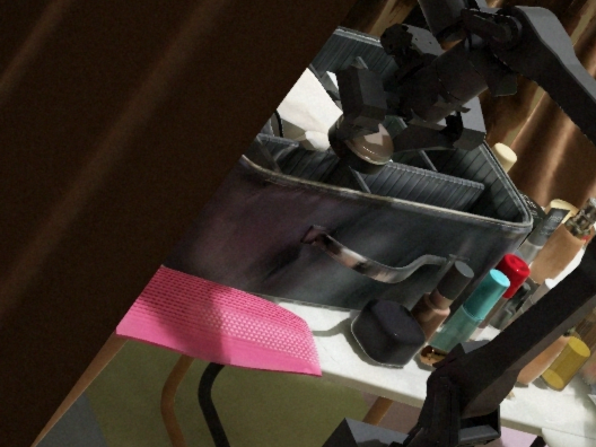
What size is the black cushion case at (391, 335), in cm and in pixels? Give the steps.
Physical span ≈ 7.7 cm
Edges: (361, 311), (415, 354)
Span in pixels = sqrt((415 - 361)^2 + (354 - 311)^2) = 69 px
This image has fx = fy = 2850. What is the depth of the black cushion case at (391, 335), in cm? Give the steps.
Depth = focal length * physical span / span in pixels = 2850 * 7.7 / 69 = 318.0 cm
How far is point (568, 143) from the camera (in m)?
4.21
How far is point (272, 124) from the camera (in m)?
3.20
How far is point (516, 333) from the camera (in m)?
2.94
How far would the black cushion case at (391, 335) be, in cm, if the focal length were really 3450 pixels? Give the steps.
Depth = focal length * physical span / span in pixels = 3450 * 7.7 / 69 = 385.0 cm
